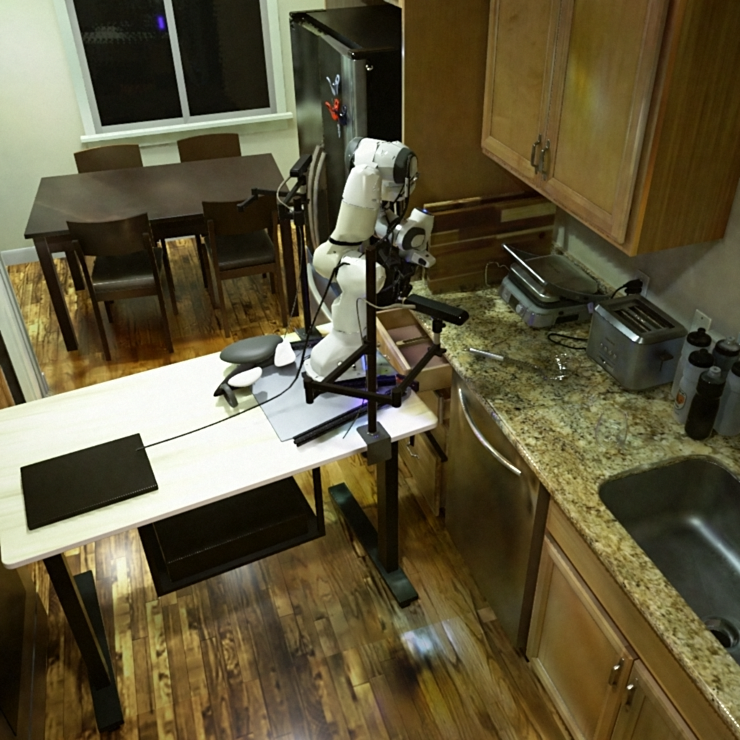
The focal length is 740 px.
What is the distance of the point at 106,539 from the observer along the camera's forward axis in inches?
118.43

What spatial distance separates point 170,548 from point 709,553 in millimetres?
1560

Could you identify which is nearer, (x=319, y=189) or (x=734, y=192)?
(x=734, y=192)

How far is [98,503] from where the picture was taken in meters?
1.916

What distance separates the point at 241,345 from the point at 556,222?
4.415ft

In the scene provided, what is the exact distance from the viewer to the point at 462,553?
2760 mm

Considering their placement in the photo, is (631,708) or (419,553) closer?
(631,708)

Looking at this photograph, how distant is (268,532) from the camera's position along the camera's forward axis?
2.314 metres

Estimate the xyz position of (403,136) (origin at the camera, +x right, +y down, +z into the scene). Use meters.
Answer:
(0.118, -0.819, 2.578)

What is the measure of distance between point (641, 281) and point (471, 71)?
36.19 inches

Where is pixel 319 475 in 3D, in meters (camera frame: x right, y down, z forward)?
(-0.156, 0.322, 2.255)

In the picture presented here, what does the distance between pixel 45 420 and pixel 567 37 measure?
1.881 metres

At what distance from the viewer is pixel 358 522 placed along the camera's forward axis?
2949mm

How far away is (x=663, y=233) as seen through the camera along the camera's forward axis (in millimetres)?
1983

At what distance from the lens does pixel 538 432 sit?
211.4 centimetres

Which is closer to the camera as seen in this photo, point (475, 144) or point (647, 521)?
point (647, 521)

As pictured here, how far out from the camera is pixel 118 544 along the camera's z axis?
2984 mm
